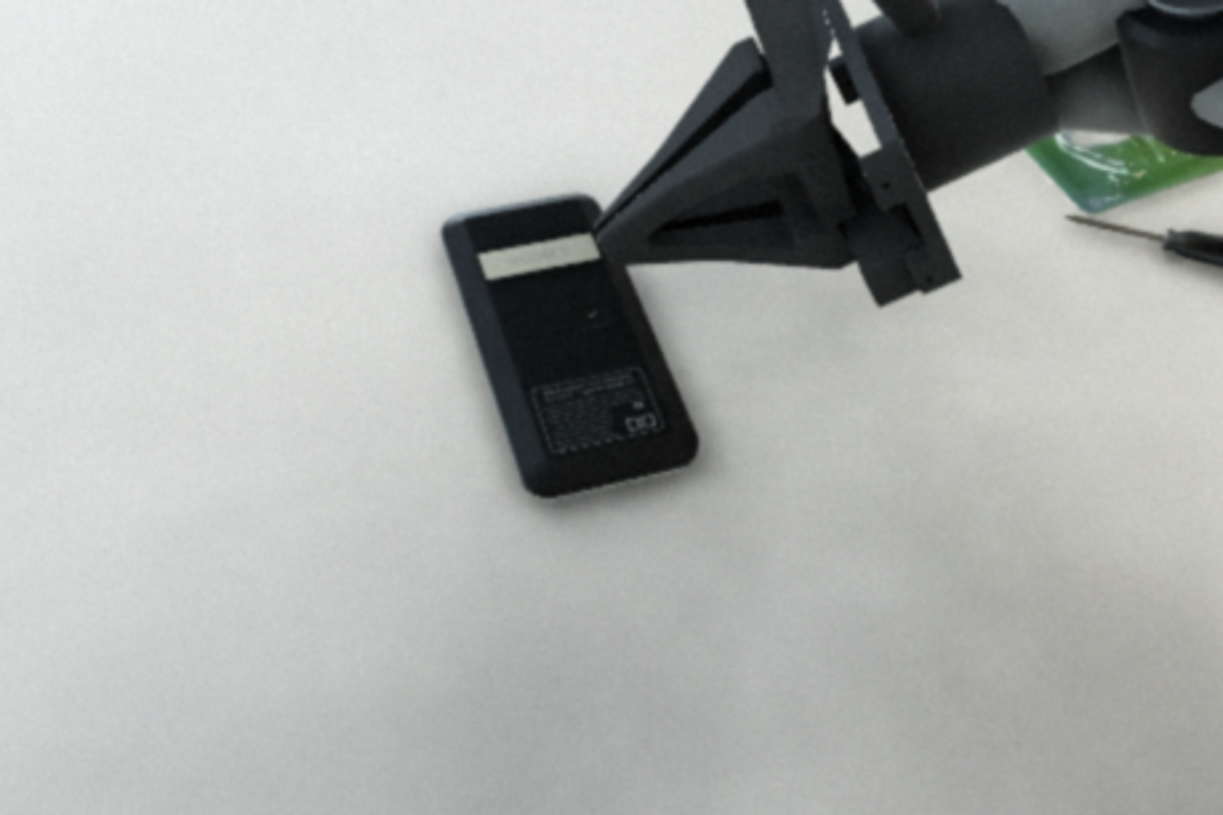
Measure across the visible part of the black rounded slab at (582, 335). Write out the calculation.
True size ≈ 6.0 cm
Opposite edges: (482, 369), (647, 314)
Apparent size = √((647 - 482)² + (369 - 314)²) = 174 px
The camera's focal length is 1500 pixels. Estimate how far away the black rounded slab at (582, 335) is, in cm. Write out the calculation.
Distance from the camera = focal length × true size / apparent size = 1500 × 6.0 / 174 = 51.7 cm
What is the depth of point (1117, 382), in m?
0.523
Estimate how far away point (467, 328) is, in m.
0.516
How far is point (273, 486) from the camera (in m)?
0.468
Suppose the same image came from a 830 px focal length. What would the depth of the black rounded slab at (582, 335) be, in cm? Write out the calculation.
Distance from the camera = focal length × true size / apparent size = 830 × 6.0 / 174 = 28.6 cm
